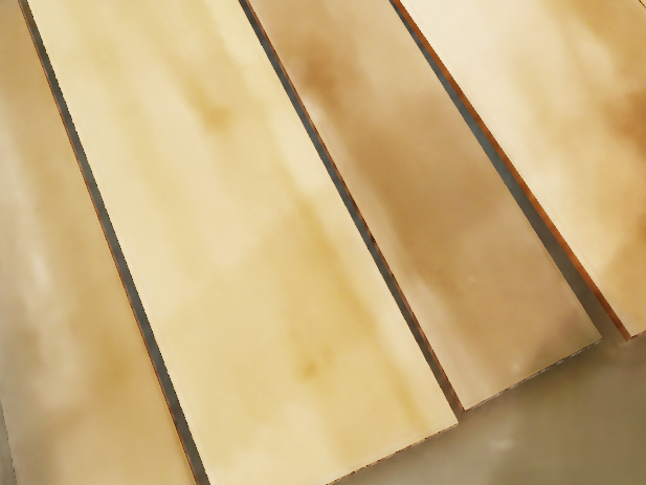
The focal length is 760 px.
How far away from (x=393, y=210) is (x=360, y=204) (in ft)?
0.036

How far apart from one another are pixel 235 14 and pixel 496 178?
118mm

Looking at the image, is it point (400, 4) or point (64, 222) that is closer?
point (64, 222)

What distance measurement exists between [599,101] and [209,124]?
13.9 cm

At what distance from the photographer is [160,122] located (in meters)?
0.271

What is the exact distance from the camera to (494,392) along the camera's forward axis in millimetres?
228

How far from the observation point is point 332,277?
245 mm

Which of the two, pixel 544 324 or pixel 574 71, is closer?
pixel 544 324

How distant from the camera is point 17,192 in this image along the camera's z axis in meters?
0.262

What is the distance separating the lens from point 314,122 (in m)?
0.268

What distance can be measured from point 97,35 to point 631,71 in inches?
7.82

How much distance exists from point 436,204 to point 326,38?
3.12 inches

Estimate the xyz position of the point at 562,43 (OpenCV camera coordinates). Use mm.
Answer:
(89, -74, 277)

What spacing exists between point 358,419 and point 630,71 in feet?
0.522

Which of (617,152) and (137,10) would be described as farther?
(137,10)

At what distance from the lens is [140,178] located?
0.262 metres

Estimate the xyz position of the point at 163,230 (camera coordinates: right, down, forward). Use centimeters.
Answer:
(-5.3, -0.4, 25.4)

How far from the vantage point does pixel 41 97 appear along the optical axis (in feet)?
0.909

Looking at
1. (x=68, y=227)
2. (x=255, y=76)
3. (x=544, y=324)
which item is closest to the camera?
(x=544, y=324)

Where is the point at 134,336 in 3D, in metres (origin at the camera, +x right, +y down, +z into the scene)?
(-0.059, 0.030, 0.240)

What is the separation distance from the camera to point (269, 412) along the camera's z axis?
229mm

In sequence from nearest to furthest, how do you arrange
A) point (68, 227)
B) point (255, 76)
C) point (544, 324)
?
1. point (544, 324)
2. point (68, 227)
3. point (255, 76)

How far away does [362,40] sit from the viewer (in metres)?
0.281
